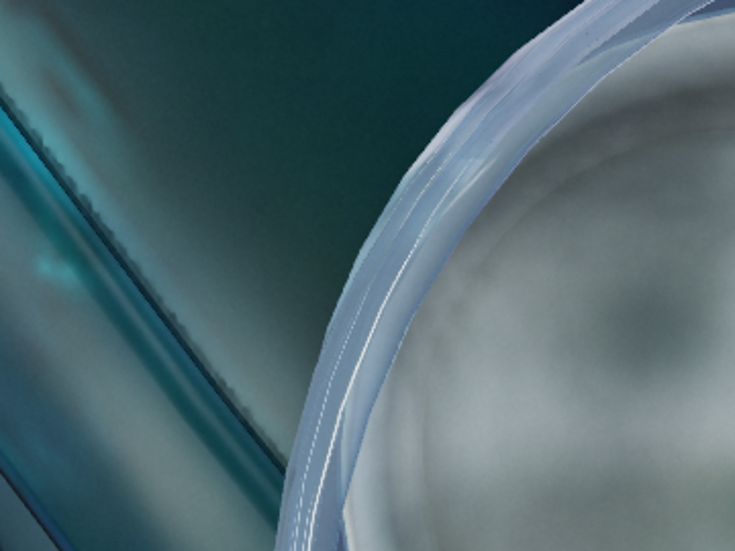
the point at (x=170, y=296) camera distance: 30 centimetres
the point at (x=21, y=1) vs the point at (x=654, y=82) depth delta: 4 centimetres
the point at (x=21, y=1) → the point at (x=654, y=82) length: 14 centimetres
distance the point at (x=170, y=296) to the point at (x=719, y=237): 12 centimetres
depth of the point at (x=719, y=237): 28 centimetres
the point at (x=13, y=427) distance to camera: 29 centimetres
